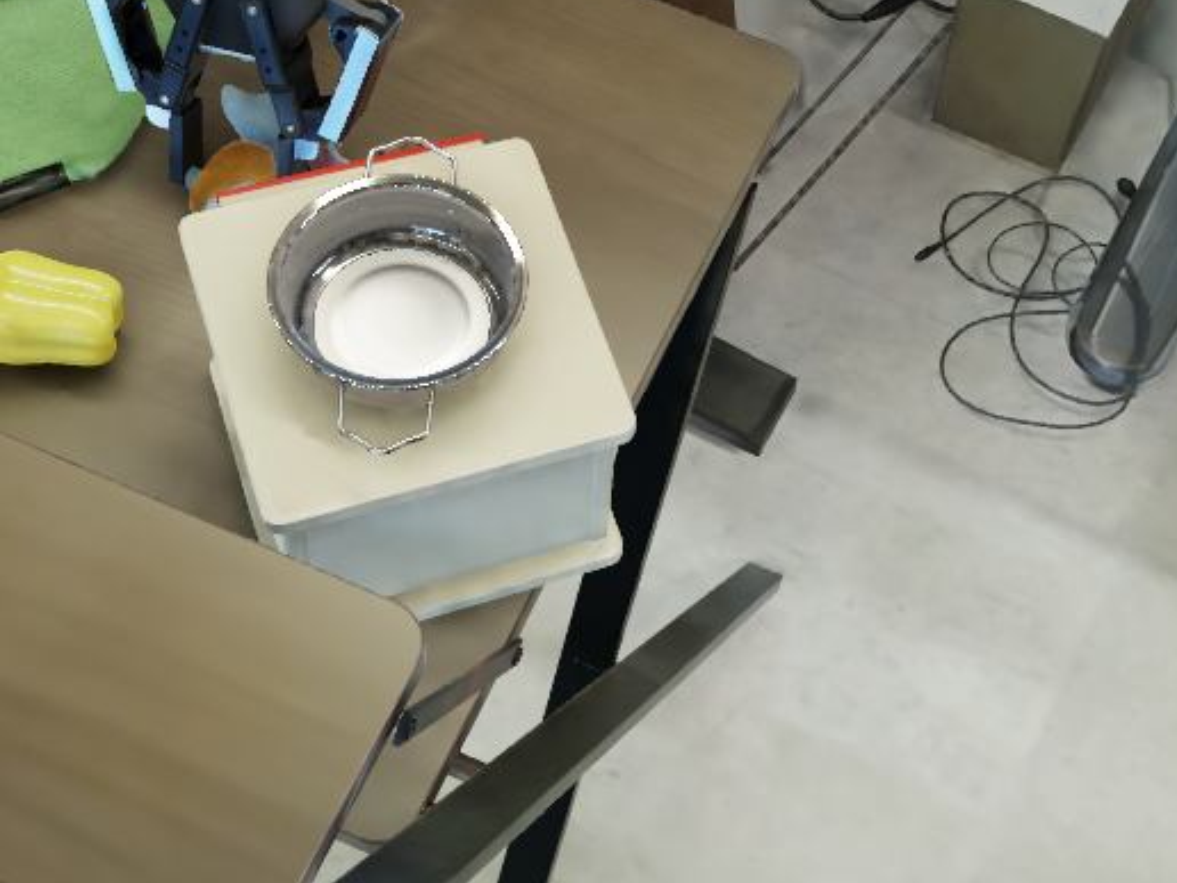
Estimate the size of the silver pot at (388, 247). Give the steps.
Actual span ≈ 9.8 cm
Opposite edges: (314, 198), (472, 383)
Span in pixels = √((472 − 314)² + (383 − 198)²) = 243 px
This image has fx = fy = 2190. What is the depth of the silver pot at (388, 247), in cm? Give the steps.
Depth = focal length × actual span ÷ span in pixels = 2190 × 9.8 ÷ 243 = 88.3 cm
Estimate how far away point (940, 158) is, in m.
1.926
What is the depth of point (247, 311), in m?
0.866
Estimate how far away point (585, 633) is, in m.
1.247
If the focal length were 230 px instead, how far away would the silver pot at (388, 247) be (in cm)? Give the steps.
Depth = focal length × actual span ÷ span in pixels = 230 × 9.8 ÷ 243 = 9.3 cm
